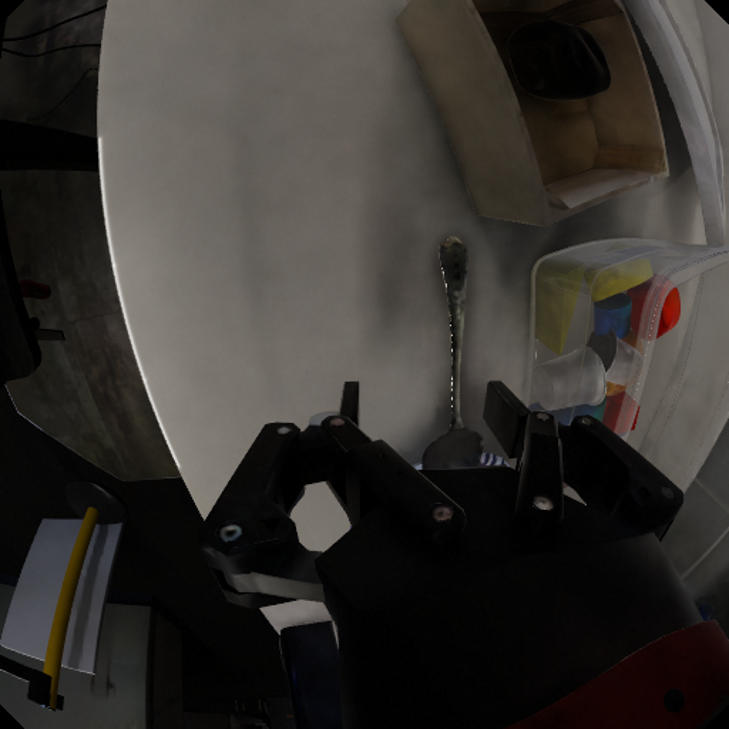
Tell me the distance from the camera to the plastic lid near [715, 227]. Round it.
about 15 cm
quick q: the spot at pixel [242, 117] under 27 cm from the cam? Reply YES or NO.
YES
How much distance separates the camera from the spot at pixel [123, 247]? Round it.
about 15 cm
the depth at the spot at pixel [373, 114]? Round it.
about 15 cm
What depth does the camera see the spot at pixel [638, 546] at? Round it.
about 4 cm
distance camera the spot at pixel [160, 257]
Round it.
about 16 cm
Pick the nearer of the spot at pixel [113, 286] and the spot at pixel [171, 212].
the spot at pixel [171, 212]
What's the straight distance from the spot at pixel [373, 114] over to the plastic lid near [715, 227]? Round it.
about 28 cm
